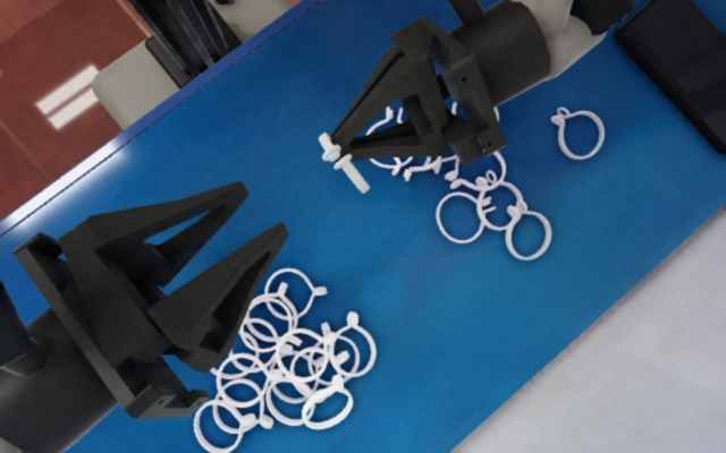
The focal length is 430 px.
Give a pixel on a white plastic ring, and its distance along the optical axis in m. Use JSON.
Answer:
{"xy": [360, 185], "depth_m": 0.271}

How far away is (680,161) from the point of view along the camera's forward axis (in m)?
0.419

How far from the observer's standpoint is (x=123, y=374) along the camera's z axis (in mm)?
178

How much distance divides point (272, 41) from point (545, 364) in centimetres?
39.0

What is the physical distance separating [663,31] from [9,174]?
53.90 inches

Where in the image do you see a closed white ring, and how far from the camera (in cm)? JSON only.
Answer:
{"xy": [328, 341], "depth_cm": 34.9}

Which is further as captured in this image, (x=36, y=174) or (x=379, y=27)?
(x=36, y=174)

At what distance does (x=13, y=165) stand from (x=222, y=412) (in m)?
1.101

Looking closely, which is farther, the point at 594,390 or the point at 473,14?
the point at 594,390

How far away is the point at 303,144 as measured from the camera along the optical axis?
15.37 inches

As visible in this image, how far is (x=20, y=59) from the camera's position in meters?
1.108

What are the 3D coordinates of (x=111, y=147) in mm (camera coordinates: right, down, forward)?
(-221, -69, 376)

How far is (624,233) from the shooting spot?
410mm

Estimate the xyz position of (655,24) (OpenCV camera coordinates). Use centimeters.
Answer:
(28.4, -19.7, 41.6)

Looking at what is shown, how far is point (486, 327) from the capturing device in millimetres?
394

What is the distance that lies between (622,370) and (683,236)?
17.3cm

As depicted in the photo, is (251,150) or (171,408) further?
(251,150)

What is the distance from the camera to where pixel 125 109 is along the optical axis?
92.3 centimetres

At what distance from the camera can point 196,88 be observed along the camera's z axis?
385mm
